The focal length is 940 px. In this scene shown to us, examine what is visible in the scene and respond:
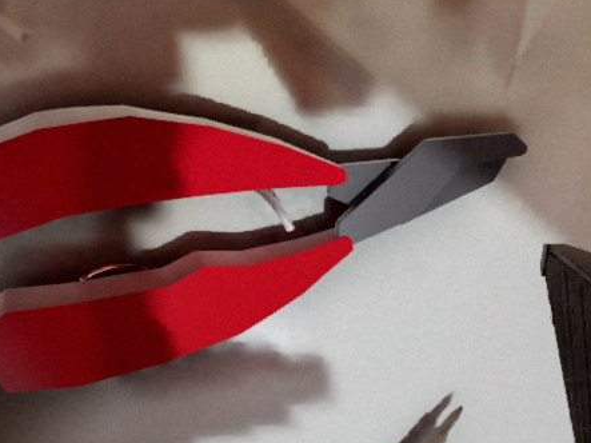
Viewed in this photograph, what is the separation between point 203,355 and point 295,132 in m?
0.057

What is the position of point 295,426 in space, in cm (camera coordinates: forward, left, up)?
(22.9, 0.0, -5.0)

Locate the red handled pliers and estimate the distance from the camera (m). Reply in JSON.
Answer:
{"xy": [19, 350], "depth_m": 0.195}

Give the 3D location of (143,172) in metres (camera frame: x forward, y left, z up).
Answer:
(0.194, 0.031, 0.010)

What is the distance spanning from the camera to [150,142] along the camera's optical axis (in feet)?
0.631

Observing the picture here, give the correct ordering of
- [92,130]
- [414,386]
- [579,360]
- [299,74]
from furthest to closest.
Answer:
[414,386]
[299,74]
[92,130]
[579,360]

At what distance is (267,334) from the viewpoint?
223 mm

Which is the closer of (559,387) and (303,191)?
(303,191)

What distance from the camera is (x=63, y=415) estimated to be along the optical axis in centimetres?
21.8

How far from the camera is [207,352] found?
0.221m

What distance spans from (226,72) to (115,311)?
58 mm

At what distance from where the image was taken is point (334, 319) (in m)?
0.225

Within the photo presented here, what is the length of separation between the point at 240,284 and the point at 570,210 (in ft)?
0.279

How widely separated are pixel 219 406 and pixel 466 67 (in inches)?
3.90

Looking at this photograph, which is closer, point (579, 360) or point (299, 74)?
point (579, 360)

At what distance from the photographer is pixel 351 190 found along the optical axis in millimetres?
212

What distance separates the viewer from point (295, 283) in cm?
20.8

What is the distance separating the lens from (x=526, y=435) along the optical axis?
9.47 inches
